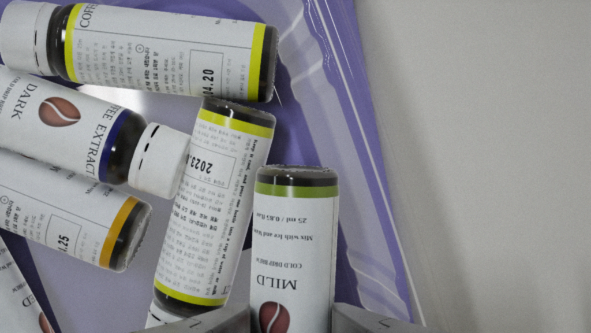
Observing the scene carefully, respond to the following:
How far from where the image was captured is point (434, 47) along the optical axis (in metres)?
0.218

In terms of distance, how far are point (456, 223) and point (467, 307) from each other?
0.093ft

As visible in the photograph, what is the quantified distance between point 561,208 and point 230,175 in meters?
0.109

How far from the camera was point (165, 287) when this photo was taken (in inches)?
7.85

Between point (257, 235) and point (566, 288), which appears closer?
point (257, 235)

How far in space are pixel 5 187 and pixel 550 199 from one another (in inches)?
6.65

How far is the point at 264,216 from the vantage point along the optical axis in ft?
0.600

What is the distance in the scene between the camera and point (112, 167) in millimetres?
196

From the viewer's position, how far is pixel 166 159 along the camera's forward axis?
0.196m

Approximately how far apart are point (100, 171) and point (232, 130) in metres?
0.041

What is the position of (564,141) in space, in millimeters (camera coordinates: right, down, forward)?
(87, -8, 220)

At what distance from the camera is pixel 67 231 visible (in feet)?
0.644

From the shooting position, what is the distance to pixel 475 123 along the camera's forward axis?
0.721 ft

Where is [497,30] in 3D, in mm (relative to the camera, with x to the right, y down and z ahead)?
(65, -43, 217)

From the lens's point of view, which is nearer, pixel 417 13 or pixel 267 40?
pixel 267 40

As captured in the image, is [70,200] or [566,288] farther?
[566,288]

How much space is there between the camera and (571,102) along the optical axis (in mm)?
219
